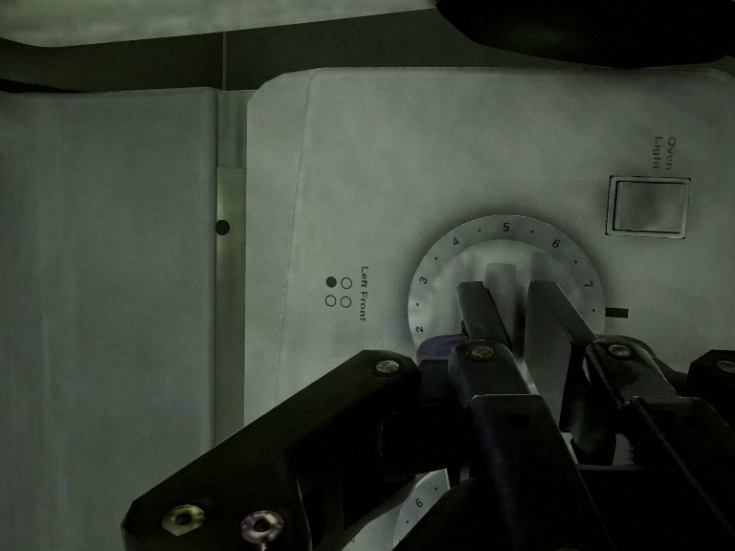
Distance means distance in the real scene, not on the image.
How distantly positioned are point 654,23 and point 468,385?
0.116 meters

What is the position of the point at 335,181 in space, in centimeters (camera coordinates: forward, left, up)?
(20.0, 1.0, 2.9)

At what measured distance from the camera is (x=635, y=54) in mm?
169

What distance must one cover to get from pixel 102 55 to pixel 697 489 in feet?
1.001

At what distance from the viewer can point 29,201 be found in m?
0.285

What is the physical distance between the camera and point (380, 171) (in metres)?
0.196

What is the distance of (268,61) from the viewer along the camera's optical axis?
35.7cm

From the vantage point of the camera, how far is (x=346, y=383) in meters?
0.113

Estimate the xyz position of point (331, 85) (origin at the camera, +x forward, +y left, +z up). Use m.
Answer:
(0.197, 0.011, 0.057)

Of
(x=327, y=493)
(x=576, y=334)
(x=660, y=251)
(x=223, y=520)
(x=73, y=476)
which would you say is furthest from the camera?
(x=73, y=476)

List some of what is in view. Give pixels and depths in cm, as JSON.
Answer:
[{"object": "oven light switch", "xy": [657, 198], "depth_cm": 17.6}]

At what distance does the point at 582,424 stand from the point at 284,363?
10.8cm

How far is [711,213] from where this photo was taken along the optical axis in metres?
0.175

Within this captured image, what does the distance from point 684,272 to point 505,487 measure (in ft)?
0.405

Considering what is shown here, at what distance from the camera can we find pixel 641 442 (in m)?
0.097

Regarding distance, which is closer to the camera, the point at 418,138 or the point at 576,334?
the point at 576,334

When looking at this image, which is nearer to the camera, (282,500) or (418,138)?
(282,500)

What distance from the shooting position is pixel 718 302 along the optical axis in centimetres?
17.7
